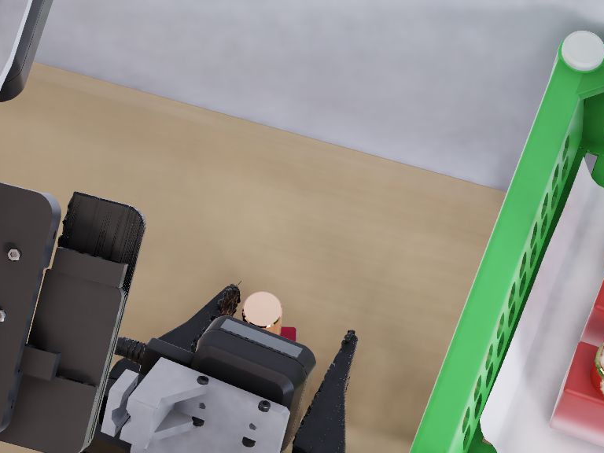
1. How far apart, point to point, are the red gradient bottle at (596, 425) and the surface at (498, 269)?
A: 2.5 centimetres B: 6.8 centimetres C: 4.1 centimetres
B
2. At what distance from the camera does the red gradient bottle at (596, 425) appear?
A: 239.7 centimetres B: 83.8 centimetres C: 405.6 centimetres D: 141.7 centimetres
B
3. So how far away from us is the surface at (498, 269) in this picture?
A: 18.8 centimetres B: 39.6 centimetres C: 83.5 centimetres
C
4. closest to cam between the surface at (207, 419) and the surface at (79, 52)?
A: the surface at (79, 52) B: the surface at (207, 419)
B
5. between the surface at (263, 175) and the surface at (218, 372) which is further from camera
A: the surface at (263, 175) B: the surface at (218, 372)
A
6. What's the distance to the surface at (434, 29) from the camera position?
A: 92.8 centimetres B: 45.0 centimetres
A
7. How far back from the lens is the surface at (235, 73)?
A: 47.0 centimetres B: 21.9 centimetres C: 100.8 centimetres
C
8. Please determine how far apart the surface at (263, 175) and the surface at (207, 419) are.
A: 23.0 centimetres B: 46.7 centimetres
A
